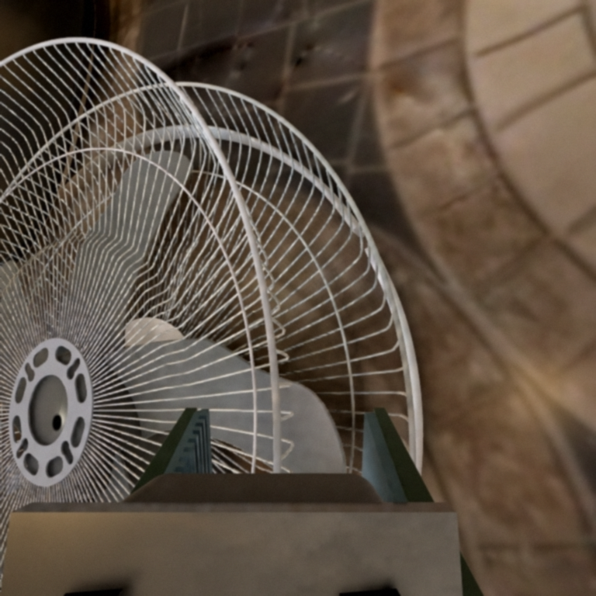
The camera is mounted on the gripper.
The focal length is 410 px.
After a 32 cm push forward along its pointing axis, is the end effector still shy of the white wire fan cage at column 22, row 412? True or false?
False
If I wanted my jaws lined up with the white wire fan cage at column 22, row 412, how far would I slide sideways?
18.1 cm to the left
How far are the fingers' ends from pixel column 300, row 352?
Roughly 12.3 cm
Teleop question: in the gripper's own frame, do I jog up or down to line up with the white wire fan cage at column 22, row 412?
Down
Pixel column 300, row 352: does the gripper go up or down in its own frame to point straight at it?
Down
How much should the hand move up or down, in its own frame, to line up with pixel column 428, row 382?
1.7 cm down
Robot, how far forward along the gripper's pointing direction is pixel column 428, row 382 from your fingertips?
Roughly 8.1 cm
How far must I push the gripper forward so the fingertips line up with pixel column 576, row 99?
Roughly 9.9 cm
